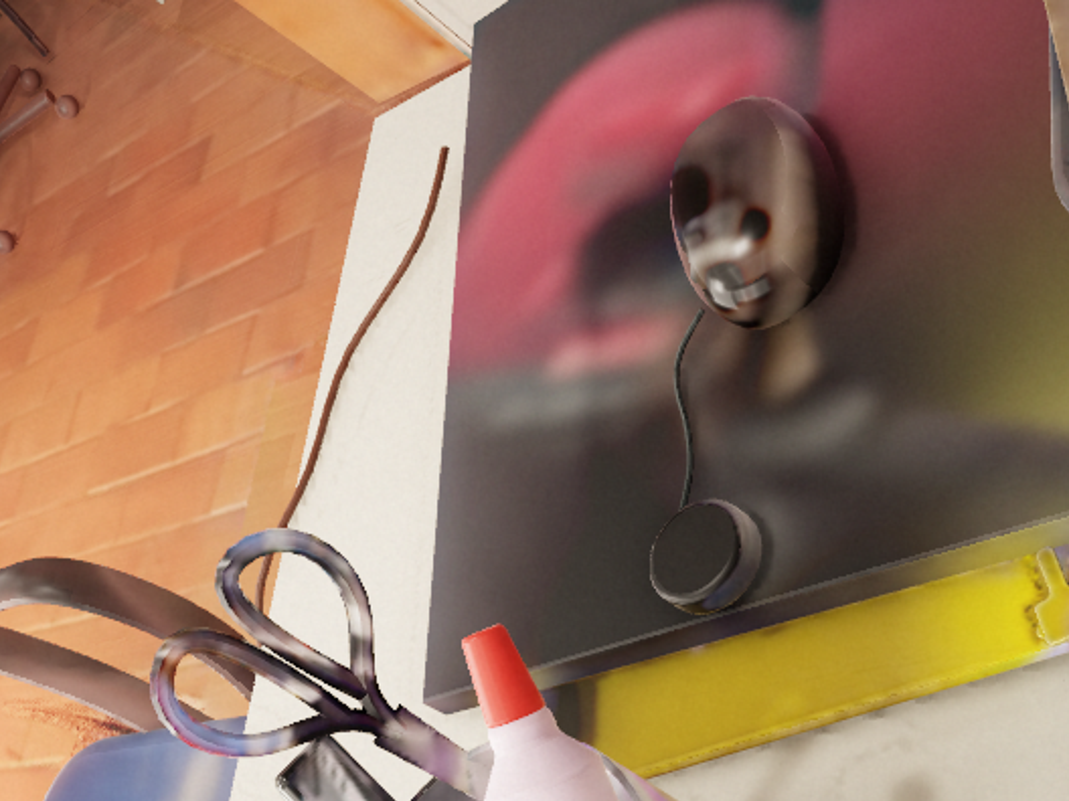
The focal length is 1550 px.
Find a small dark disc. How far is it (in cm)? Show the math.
Position in the image: (707, 559)
Edge pixels: (674, 604), (738, 508)
Apparent size = √((738 - 674)² + (604 - 508)²) = 115 px
Real size ≈ 3.7 cm
Depth = focal length × real size / apparent size = 1550 × 3.7 / 115 = 49.9 cm
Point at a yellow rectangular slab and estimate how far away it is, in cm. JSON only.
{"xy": [675, 713], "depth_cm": 52.3}
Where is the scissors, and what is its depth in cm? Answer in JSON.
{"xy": [403, 737], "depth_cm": 45.5}
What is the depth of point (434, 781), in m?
0.470
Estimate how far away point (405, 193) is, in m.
0.801
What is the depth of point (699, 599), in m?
0.498
